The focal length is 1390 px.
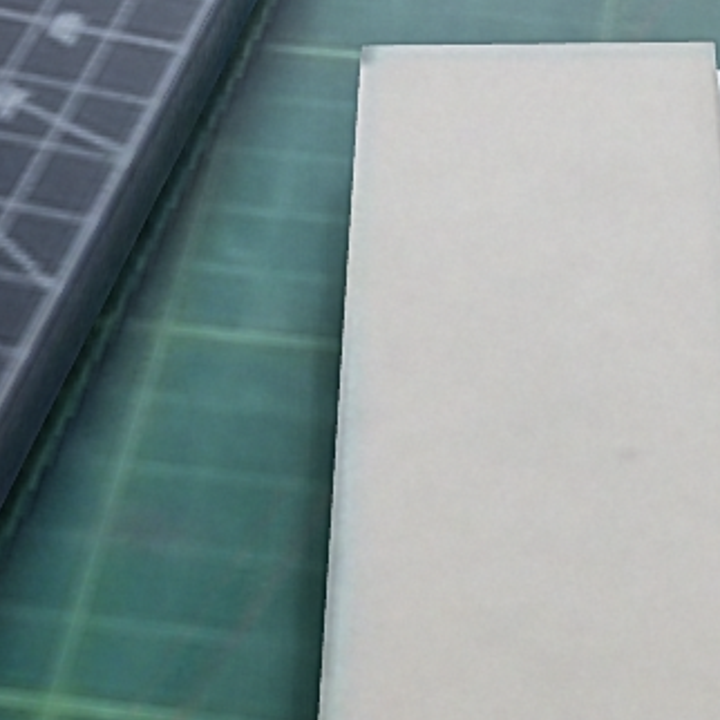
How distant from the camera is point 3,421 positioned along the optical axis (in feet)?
0.52

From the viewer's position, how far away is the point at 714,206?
153mm

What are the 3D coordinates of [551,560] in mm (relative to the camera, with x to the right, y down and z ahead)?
(18, 19, 130)

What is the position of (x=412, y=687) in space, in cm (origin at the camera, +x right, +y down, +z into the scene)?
(0.5, 3.0, 12.5)

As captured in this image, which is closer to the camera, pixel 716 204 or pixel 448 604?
pixel 448 604

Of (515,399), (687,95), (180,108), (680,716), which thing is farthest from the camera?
(180,108)

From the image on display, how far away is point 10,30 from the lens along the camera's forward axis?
19.2 cm

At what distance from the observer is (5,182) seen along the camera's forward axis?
17.7 centimetres

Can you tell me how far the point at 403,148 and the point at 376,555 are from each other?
53 mm

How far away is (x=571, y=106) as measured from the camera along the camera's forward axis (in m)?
0.16

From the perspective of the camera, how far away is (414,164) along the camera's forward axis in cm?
16.2

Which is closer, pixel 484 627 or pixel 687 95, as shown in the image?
pixel 484 627

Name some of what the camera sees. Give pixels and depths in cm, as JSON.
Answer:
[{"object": "grey board strip", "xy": [510, 609], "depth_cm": 12.8}]

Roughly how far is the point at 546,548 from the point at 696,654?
0.057 feet

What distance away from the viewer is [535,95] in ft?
0.54

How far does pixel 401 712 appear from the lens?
0.12 m

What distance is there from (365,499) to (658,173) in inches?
2.04

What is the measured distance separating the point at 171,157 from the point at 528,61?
1.94 inches
